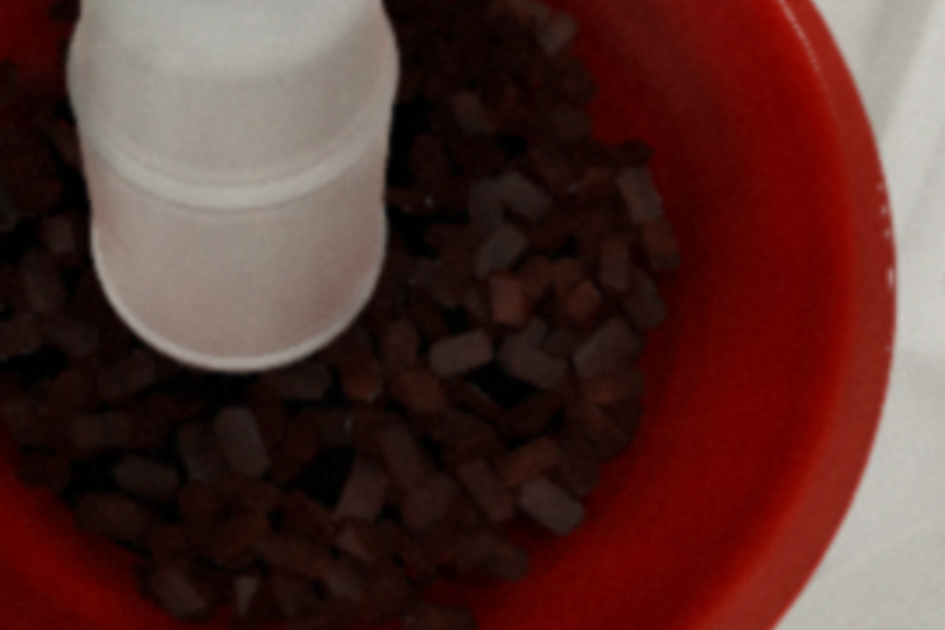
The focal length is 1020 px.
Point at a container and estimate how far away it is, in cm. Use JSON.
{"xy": [211, 110], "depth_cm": 9.2}
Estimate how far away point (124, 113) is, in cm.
9.7
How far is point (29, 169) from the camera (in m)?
0.153
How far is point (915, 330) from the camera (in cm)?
19.3
